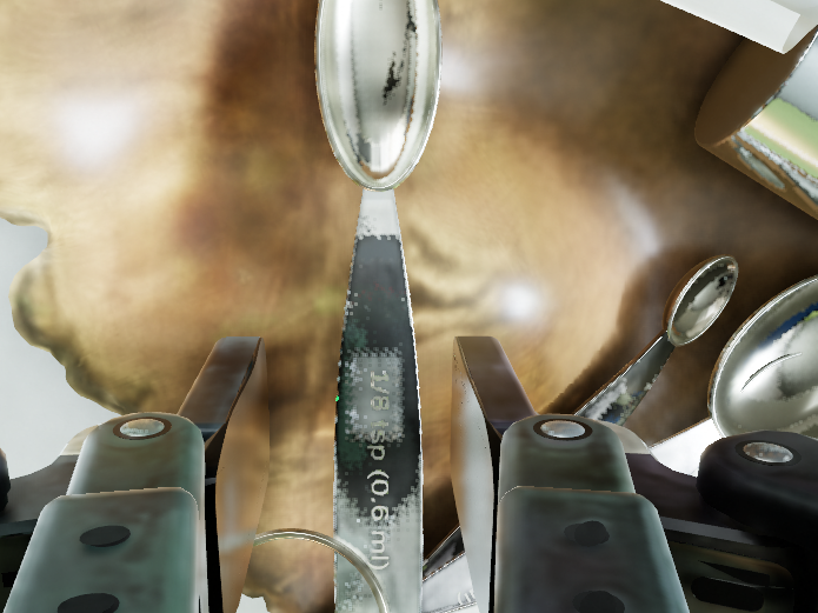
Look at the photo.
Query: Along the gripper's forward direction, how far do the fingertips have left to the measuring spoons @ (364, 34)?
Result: Approximately 2.4 centimetres.
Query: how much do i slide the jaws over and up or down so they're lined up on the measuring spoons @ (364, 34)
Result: Shift it 0.1 centimetres to the right and 5.3 centimetres up.
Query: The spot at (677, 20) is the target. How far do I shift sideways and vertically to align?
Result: 5.6 centimetres to the right and 5.5 centimetres up, then it's aligned.
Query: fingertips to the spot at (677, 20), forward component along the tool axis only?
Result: Looks like 4.4 centimetres.
